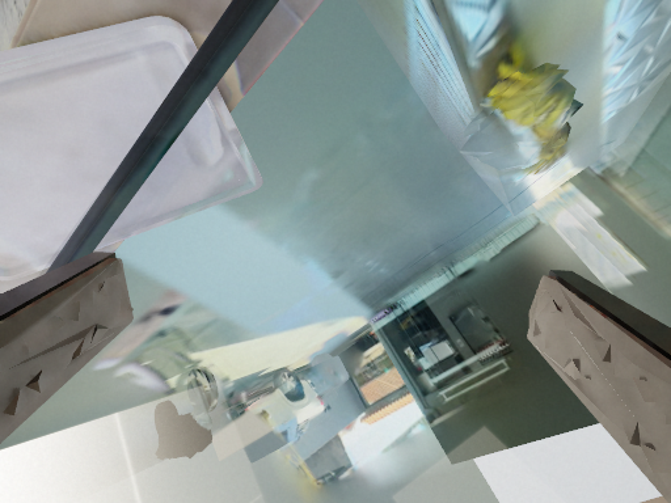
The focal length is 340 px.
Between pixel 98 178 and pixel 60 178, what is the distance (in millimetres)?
43

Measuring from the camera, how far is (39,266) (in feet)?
1.838

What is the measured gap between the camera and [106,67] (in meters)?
0.378

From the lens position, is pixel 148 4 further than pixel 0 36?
No

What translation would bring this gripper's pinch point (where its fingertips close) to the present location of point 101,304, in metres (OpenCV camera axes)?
(-0.043, 0.000, -0.008)

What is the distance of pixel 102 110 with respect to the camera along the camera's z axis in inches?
16.32

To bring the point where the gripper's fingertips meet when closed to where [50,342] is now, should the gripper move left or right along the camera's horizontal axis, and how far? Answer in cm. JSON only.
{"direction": "left", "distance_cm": 4.3}

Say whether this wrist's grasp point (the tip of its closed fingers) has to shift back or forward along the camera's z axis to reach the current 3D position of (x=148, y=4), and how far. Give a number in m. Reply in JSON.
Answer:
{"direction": "forward", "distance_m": 0.282}

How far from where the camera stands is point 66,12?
0.328 metres

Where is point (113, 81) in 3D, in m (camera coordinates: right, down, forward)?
(-0.257, -0.196, 0.393)

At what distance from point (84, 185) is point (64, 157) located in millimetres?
56

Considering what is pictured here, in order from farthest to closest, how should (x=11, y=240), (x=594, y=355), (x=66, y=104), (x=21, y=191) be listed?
(x=11, y=240)
(x=21, y=191)
(x=66, y=104)
(x=594, y=355)

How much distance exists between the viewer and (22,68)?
1.091 feet

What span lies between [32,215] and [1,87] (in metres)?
0.206

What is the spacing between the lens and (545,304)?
67 mm

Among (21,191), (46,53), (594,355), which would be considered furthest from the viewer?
(21,191)

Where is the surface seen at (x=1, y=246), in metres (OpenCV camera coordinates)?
(-0.497, -0.007, 0.507)

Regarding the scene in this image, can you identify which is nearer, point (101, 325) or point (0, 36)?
point (101, 325)

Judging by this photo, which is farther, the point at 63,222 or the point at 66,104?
the point at 63,222

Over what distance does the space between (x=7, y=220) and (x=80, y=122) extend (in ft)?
0.647

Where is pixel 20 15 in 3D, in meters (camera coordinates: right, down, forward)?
(-0.390, -0.293, 0.421)

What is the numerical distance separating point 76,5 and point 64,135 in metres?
0.154

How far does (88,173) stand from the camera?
47.6 cm

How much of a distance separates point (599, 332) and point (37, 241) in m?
0.697

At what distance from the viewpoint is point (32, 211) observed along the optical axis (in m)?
0.482

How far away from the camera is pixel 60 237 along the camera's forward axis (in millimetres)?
547

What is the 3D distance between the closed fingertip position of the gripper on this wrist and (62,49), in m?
0.431
